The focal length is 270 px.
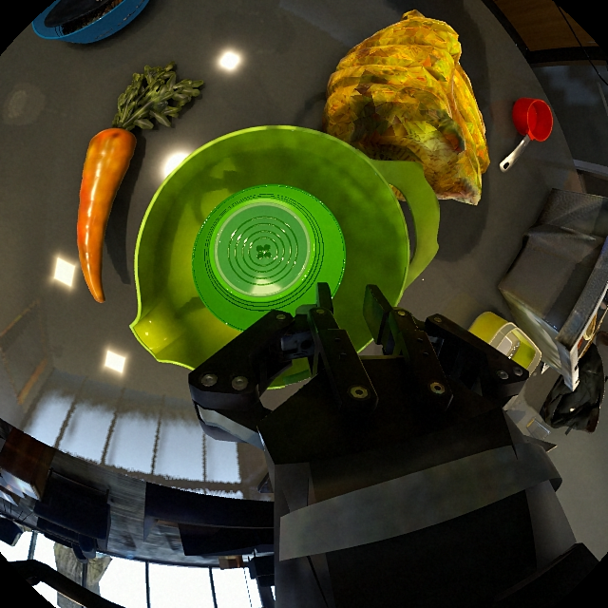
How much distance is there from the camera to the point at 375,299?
0.479ft

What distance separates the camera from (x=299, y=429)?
0.071m

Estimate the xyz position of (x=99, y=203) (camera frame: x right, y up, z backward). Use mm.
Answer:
(-153, 75, -152)

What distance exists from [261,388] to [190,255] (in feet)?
0.486

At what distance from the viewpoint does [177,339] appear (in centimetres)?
19.1

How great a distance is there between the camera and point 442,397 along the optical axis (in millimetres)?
70

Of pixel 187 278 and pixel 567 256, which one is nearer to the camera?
pixel 187 278

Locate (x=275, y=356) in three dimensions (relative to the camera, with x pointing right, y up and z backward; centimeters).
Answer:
(-1.3, -2.4, -12.3)

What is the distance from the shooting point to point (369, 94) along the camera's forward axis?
0.493ft

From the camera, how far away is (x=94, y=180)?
142 millimetres

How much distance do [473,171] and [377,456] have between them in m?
0.238

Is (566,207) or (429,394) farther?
(566,207)

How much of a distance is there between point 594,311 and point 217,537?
6.608 feet

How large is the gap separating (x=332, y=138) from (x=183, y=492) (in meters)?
1.880

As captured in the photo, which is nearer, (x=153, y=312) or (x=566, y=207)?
(x=153, y=312)

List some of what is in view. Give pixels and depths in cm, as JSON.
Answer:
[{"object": "orange carrot", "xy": [105, 168], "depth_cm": 14.3}, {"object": "red cup", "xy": [526, 118], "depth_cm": 20.2}]

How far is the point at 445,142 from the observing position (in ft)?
0.472

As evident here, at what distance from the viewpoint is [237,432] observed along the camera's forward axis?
78 mm
